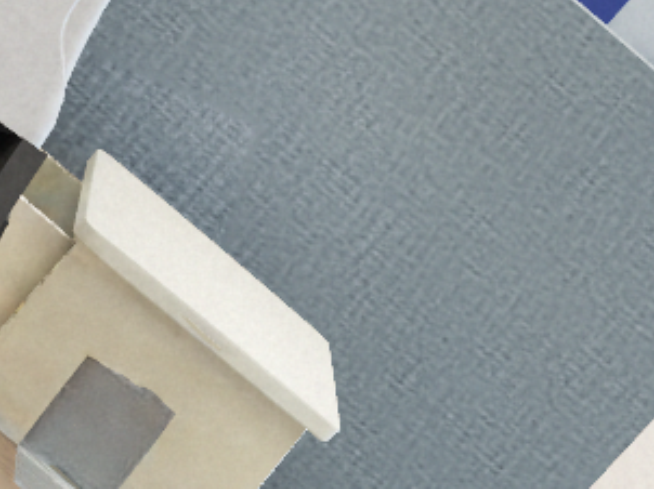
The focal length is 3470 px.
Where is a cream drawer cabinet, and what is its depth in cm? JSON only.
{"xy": [172, 347], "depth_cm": 156.1}
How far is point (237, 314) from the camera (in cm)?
160.1
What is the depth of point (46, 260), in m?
1.563
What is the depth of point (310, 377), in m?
1.605
